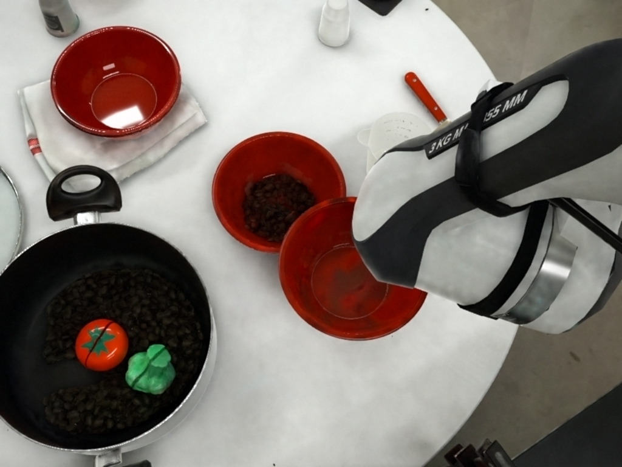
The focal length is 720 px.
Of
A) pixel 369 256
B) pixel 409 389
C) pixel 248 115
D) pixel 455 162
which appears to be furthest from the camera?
pixel 248 115

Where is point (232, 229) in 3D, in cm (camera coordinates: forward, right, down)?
(84.9, -9.3, -0.5)

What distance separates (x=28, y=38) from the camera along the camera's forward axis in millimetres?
1003

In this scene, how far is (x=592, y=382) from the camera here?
5.234ft

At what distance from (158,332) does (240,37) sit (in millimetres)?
439

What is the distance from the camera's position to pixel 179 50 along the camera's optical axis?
1.01 metres

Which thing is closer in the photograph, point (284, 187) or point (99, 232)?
point (99, 232)

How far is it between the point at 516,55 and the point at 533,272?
160.1 cm

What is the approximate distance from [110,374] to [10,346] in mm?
117

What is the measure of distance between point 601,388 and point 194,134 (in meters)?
1.13

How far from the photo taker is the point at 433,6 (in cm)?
105.7

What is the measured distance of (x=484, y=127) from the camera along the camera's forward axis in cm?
37.4

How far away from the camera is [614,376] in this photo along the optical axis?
63.07 inches

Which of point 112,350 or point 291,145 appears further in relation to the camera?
point 291,145

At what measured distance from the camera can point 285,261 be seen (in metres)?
0.76

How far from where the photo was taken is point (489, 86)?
61.3cm

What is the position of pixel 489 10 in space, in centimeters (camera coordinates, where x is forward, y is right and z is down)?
(197.0, 49.2, -61.4)
